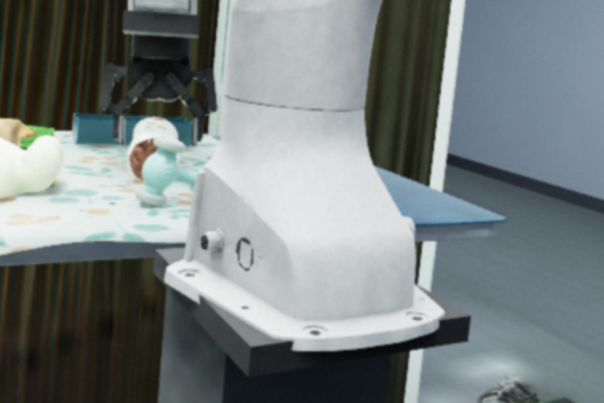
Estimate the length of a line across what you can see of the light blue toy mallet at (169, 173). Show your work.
Real size ≈ 7.3 cm
Endpoints: (158, 205), (181, 141)
Size in pixels = √((181 − 158)² + (205 − 141)²) = 68 px
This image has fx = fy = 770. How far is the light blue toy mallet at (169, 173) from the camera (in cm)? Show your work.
Depth = focal length × real size / size in pixels = 770 × 7.3 / 68 = 82.7 cm
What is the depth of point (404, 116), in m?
1.56
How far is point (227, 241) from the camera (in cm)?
56.1
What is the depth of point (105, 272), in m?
1.66
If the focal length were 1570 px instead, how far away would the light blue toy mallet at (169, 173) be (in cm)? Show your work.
Depth = focal length × real size / size in pixels = 1570 × 7.3 / 68 = 168.5 cm
